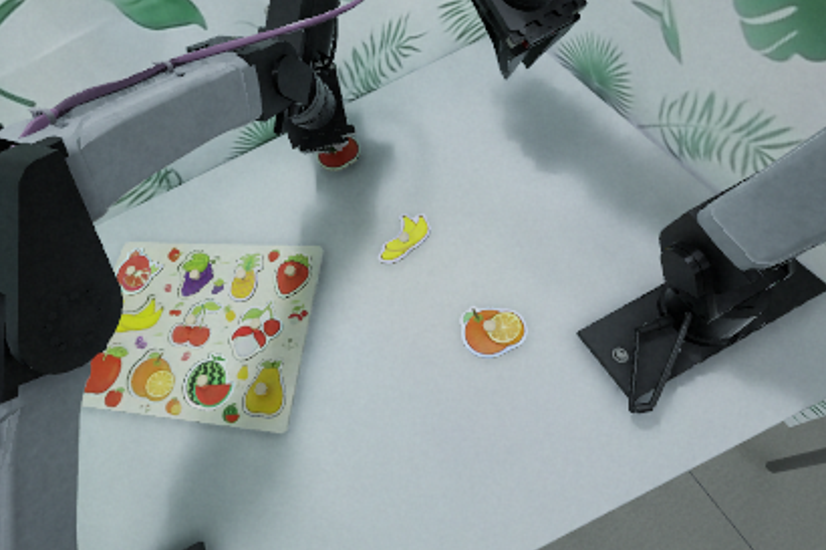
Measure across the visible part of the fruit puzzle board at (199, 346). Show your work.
Actual size ≈ 22.1 cm
Opposite edges: (189, 420), (213, 244)
Apparent size = √((213 - 189)² + (420 - 244)²) = 178 px
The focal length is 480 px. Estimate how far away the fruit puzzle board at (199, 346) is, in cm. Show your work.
Distance = focal length × actual size / apparent size = 480 × 22.1 / 178 = 59.6 cm
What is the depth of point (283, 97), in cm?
42.3
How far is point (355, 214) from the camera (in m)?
0.627
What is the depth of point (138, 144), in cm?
30.5
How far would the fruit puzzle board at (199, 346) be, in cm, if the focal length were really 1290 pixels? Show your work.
Distance = focal length × actual size / apparent size = 1290 × 22.1 / 178 = 160.2 cm
